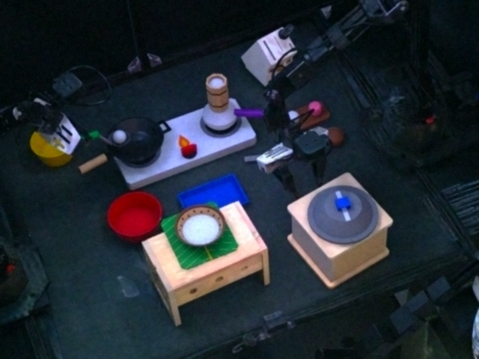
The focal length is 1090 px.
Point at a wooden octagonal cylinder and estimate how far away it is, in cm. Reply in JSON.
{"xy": [215, 103], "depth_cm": 230.3}
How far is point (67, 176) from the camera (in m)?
2.347
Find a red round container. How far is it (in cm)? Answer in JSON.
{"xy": [136, 227], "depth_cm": 224.6}
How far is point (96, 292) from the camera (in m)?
2.161
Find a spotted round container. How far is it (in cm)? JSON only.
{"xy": [200, 217], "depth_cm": 208.3}
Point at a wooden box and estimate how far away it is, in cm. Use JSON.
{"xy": [318, 252], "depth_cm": 211.0}
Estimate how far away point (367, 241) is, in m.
2.101
